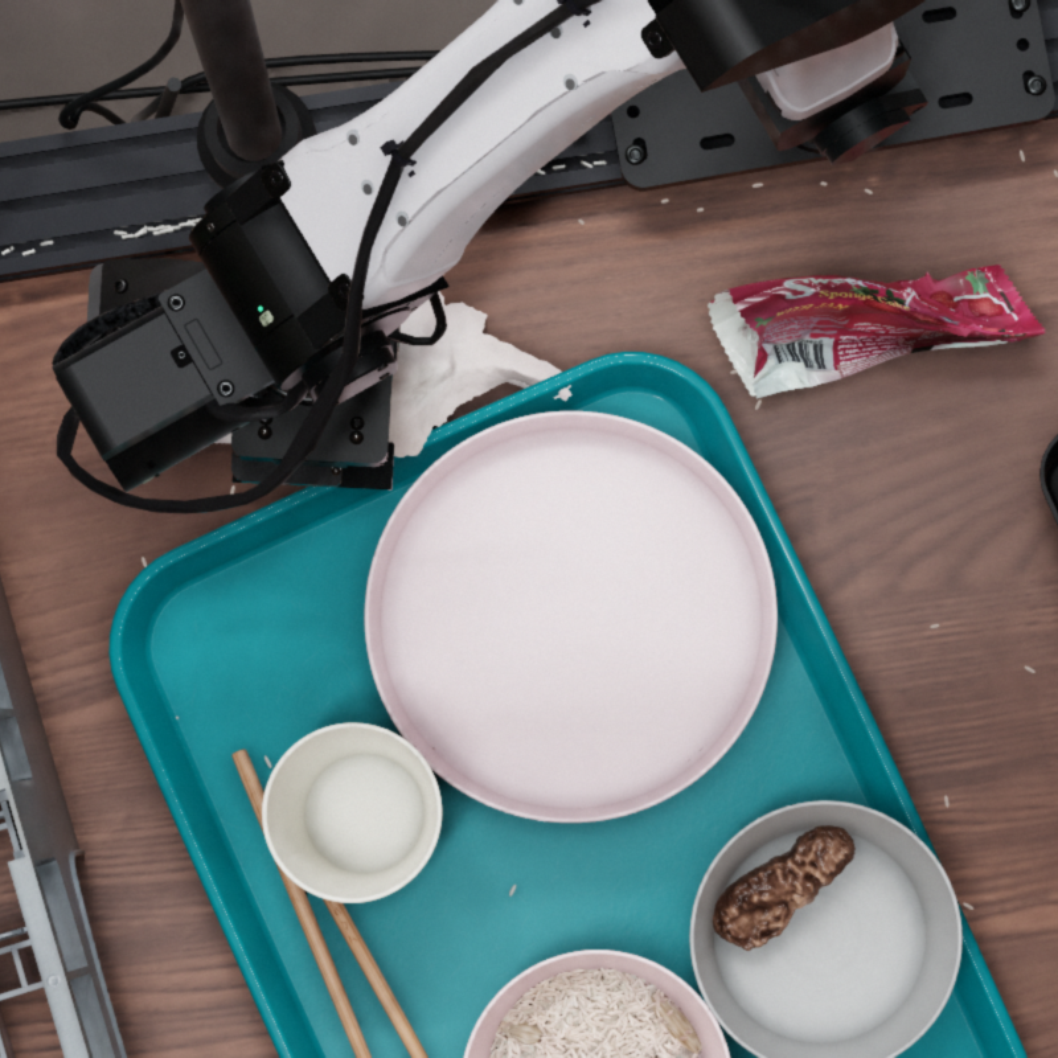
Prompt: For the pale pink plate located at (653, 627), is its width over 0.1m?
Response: yes

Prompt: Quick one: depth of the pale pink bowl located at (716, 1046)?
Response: 1.44m, roughly.

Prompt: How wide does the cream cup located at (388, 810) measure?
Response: I'd put it at 0.08m.

